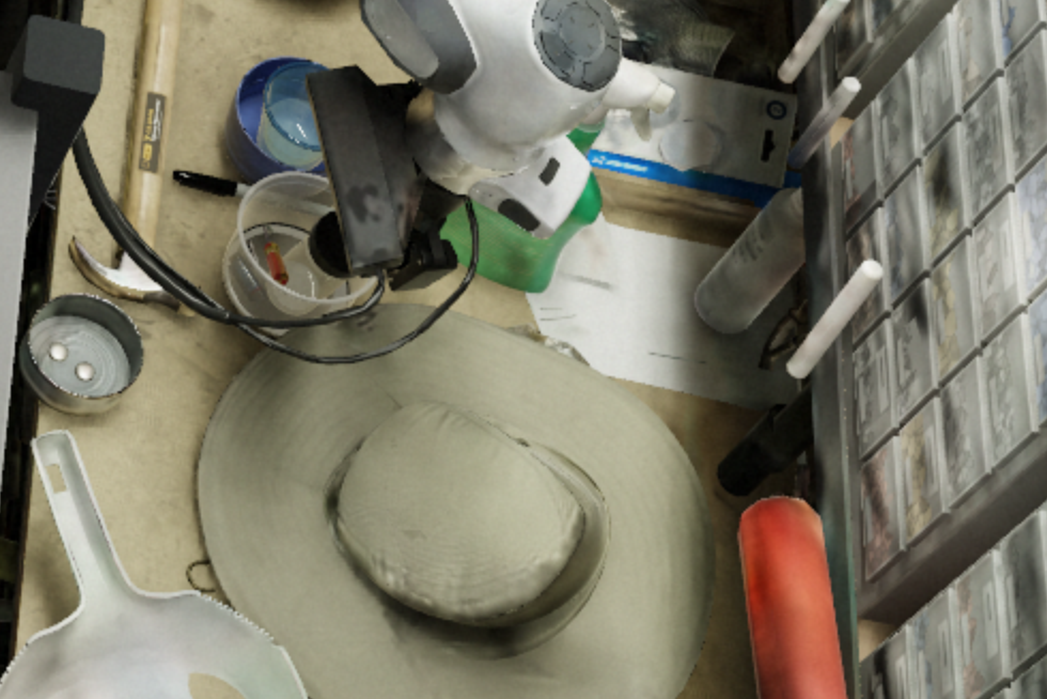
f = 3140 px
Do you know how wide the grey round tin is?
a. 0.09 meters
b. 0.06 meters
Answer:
a.
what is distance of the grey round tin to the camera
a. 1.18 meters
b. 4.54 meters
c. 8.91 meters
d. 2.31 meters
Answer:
d.
